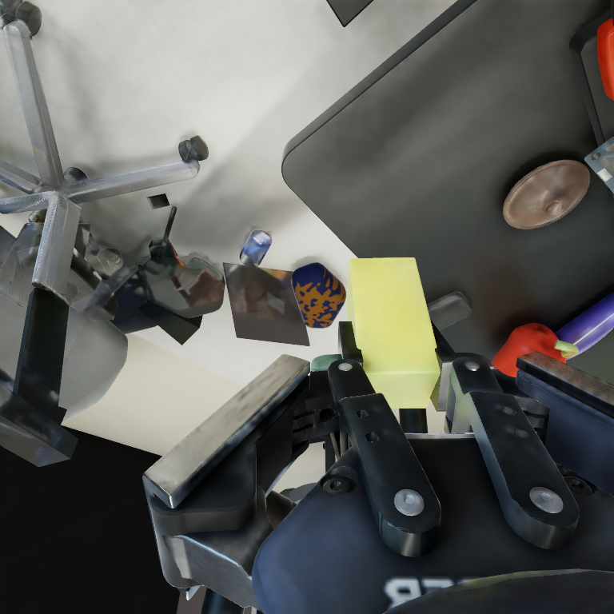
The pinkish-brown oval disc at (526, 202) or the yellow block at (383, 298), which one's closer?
The yellow block.
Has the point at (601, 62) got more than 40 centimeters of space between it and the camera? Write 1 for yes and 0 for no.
0
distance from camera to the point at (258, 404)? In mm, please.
Roughly 101 millimeters.
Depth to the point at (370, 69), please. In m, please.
Roughly 0.835 meters.
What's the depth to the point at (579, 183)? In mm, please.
Roughly 231 millimeters.
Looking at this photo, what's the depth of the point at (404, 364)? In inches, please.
Roughly 5.4 inches.
